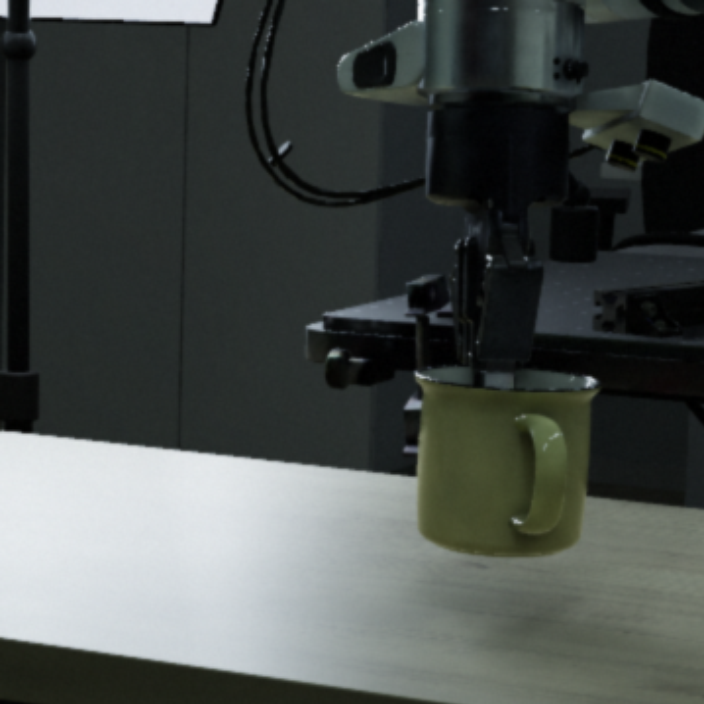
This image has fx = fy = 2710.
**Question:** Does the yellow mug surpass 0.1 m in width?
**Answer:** no

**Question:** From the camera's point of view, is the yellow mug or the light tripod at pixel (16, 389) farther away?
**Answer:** the light tripod

